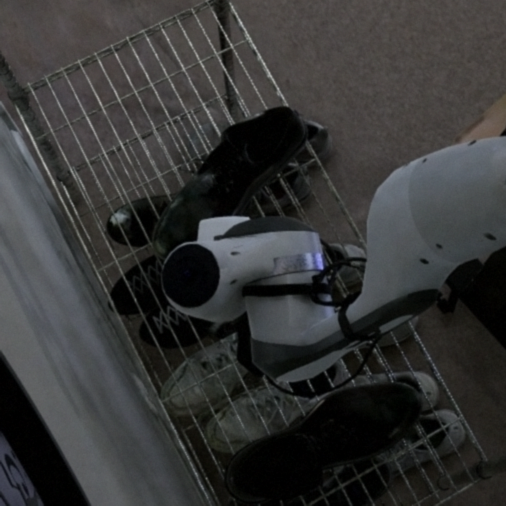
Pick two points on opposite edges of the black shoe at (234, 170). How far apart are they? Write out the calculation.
Real span ≈ 30.4 cm
Opposite edges: (152, 238), (302, 115)
Span in the image = √((302 - 152)² + (238 - 115)²) = 194 px
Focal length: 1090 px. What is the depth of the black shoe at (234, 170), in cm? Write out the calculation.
Distance from the camera = focal length × real span / span in the image = 1090 × 30.4 / 194 = 170.8 cm
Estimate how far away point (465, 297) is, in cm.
226.9
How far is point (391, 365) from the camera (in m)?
2.284
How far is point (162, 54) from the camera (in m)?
2.476
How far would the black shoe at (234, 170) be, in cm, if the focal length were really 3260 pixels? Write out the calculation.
Distance from the camera = focal length × real span / span in the image = 3260 × 30.4 / 194 = 510.8 cm
